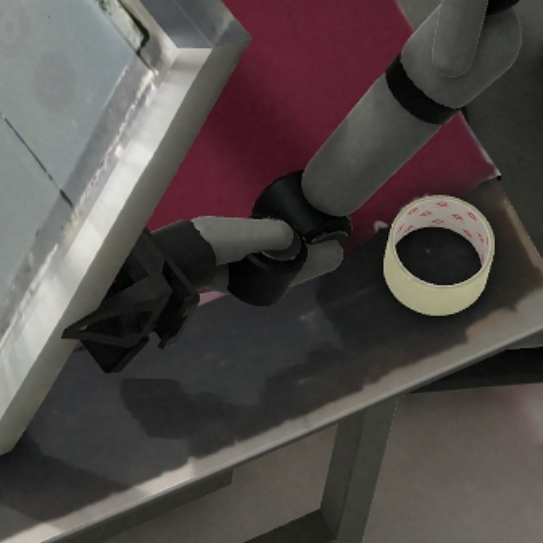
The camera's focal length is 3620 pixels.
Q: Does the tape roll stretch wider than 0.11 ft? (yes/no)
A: Yes.
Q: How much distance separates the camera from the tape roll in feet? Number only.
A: 9.5
